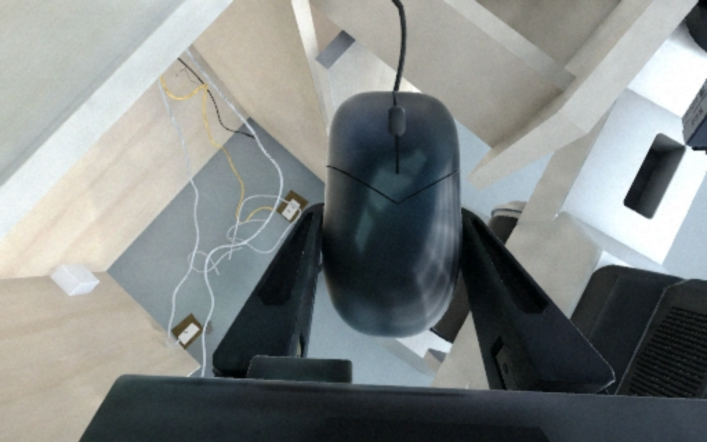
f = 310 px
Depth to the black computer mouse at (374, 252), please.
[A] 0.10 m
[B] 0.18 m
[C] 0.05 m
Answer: [A]
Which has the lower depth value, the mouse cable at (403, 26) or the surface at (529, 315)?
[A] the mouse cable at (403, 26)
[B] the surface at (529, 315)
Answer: [B]
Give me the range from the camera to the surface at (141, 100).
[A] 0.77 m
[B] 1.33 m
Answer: [A]
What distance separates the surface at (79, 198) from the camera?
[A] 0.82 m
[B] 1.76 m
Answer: [A]
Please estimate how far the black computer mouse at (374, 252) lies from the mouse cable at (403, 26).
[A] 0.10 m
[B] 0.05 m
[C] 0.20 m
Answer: [A]
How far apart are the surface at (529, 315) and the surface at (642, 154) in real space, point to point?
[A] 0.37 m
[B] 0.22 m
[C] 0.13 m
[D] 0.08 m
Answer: [A]
